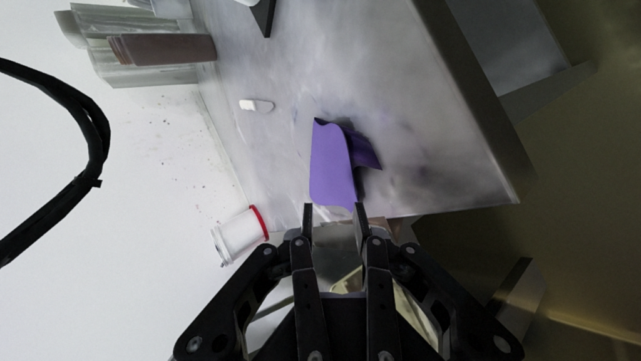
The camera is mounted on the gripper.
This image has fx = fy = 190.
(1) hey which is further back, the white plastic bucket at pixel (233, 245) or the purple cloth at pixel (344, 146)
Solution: the white plastic bucket
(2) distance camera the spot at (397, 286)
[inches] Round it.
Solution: around 21 inches
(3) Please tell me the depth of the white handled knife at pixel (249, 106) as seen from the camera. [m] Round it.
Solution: around 0.37 meters
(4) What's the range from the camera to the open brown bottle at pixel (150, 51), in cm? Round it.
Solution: around 40 centimeters
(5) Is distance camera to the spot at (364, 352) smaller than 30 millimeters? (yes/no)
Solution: no
